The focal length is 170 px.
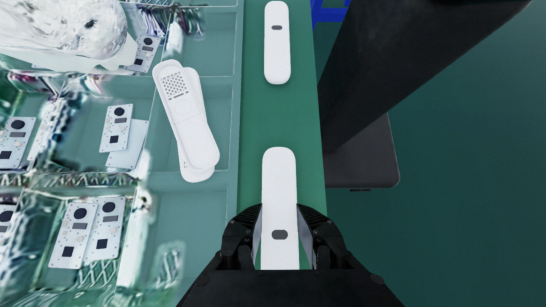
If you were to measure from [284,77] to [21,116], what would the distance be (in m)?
0.341

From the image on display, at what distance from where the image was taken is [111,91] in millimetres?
223

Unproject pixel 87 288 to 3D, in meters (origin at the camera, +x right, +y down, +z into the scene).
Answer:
(-0.188, 0.137, 0.169)

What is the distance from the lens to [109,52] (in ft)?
0.644

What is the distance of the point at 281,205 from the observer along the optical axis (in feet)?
0.586

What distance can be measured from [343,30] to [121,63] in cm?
38.6

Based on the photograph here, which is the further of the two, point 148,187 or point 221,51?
point 221,51

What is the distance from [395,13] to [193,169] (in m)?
0.290

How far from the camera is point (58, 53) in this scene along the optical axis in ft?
0.562

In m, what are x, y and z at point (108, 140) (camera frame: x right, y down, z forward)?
(-0.208, -0.016, 0.211)

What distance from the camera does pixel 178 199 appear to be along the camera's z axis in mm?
202

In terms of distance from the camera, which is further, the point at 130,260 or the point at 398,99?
the point at 398,99

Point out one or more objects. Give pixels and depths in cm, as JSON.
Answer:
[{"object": "upturned circuit board", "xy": [123, 160], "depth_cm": 20.6}, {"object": "case", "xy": [196, 144], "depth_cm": 18.7}]

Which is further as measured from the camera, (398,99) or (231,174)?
(398,99)

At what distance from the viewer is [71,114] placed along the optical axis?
202mm

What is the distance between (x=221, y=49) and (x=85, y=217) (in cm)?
27.6

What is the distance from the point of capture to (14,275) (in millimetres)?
158

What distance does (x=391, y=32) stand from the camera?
8.20 inches
